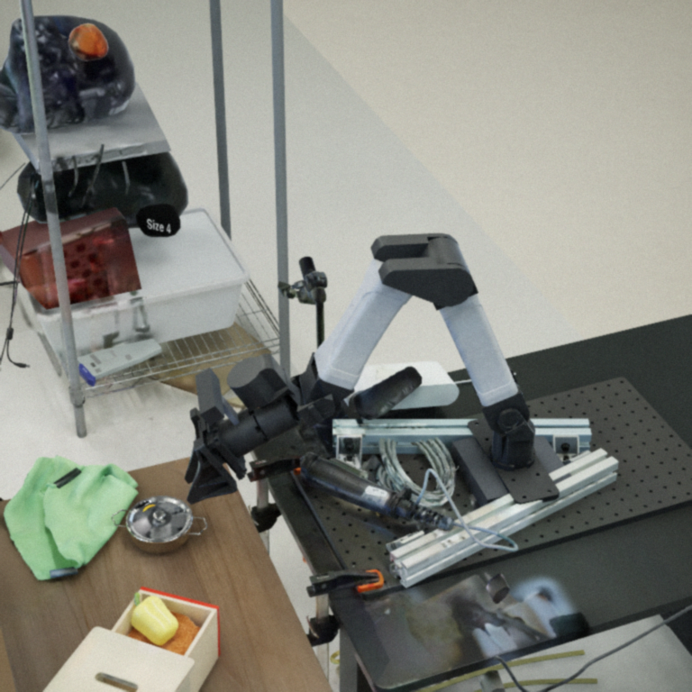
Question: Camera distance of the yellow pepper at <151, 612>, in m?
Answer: 1.94 m

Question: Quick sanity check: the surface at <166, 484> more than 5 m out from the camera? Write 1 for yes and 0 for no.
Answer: 0

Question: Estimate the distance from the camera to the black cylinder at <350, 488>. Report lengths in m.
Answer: 2.15 m

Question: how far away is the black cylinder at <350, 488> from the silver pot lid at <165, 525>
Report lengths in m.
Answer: 0.28 m

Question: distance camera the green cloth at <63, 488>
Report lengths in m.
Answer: 2.26 m

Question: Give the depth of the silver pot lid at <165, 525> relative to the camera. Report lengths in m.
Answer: 2.17 m

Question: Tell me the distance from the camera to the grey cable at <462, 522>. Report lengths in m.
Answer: 2.04 m

